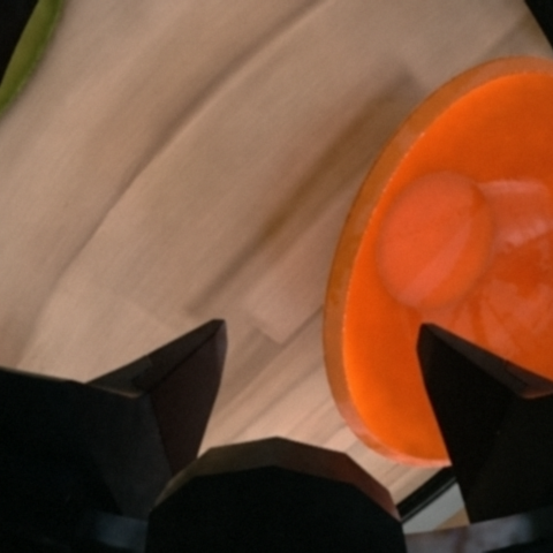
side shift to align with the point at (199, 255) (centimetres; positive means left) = +6.6
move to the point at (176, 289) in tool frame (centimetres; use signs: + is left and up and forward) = (+8.2, -2.2, +9.2)
